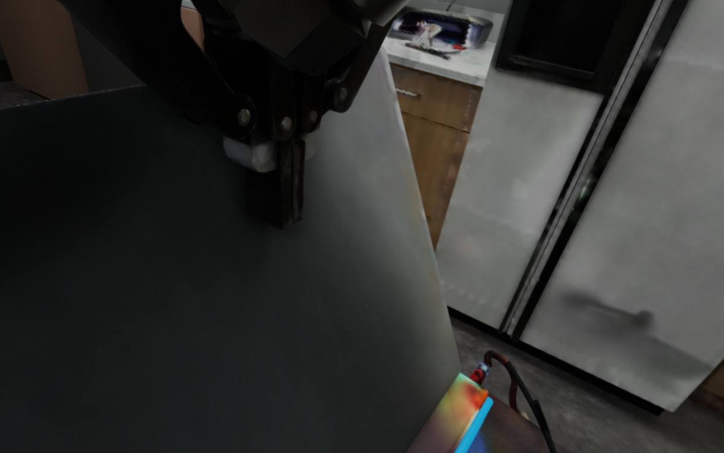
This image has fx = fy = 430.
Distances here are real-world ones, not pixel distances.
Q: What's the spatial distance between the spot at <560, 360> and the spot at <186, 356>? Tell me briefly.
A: Best guess: 1611 mm.
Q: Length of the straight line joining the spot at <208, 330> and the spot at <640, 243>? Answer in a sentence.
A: They're about 1281 mm apart.
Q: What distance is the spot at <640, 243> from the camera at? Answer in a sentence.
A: I'd estimate 1159 mm.
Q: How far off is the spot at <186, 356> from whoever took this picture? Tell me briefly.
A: 160 mm, roughly.
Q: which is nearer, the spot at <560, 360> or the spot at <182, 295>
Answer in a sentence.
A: Pretty sure it's the spot at <182, 295>.
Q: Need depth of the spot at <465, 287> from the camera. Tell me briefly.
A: Roughly 1525 mm.
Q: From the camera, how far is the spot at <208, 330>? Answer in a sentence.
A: I'd say 167 mm.
